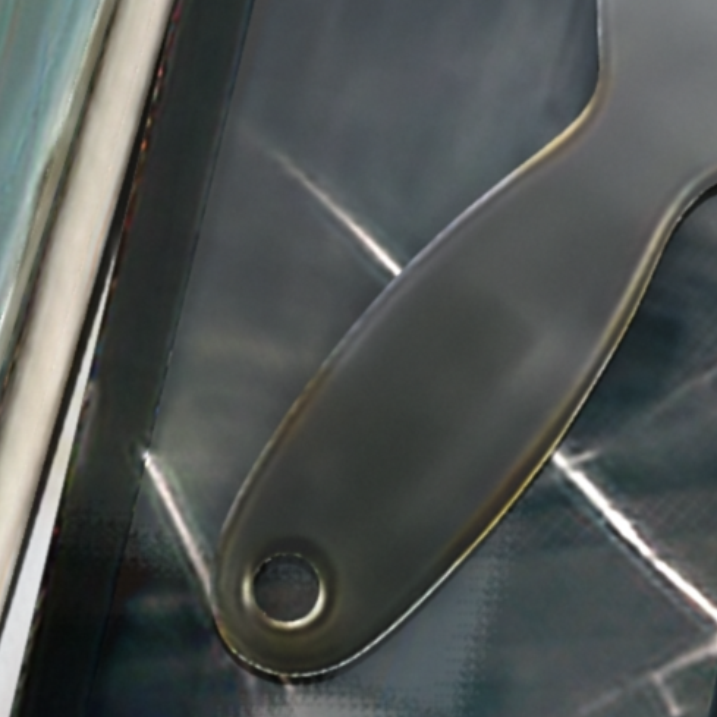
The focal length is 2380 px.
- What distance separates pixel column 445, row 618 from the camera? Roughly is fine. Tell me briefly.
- Seen from the camera, pixel column 445, row 618 lies at a depth of 35 cm.
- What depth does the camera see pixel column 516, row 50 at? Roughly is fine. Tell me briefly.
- From where the picture was taken, pixel column 516, row 50 is about 36 cm away.
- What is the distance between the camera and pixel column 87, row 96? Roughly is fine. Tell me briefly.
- Along the camera's viewing axis, pixel column 87, row 96 is 36 cm out.
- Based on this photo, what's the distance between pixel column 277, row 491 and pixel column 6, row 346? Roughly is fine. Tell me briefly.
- As the crow flies, pixel column 277, row 491 to pixel column 6, row 346 is 5 cm.
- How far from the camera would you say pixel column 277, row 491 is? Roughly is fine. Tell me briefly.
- Along the camera's viewing axis, pixel column 277, row 491 is 35 cm out.
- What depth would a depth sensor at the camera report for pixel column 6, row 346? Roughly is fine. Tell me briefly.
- The camera is separated from pixel column 6, row 346 by 35 cm.
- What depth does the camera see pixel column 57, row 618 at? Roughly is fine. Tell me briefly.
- Seen from the camera, pixel column 57, row 618 lies at a depth of 35 cm.
